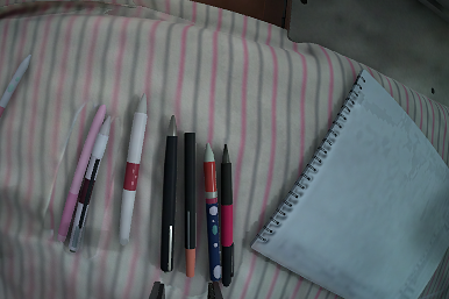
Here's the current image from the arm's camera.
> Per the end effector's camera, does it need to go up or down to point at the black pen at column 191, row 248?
Up
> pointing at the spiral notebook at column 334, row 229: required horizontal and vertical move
146 millimetres to the right and 18 millimetres up
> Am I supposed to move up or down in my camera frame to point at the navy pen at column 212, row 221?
Up
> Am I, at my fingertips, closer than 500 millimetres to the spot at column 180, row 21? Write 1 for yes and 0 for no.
1
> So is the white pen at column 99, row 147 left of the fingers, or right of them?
Left
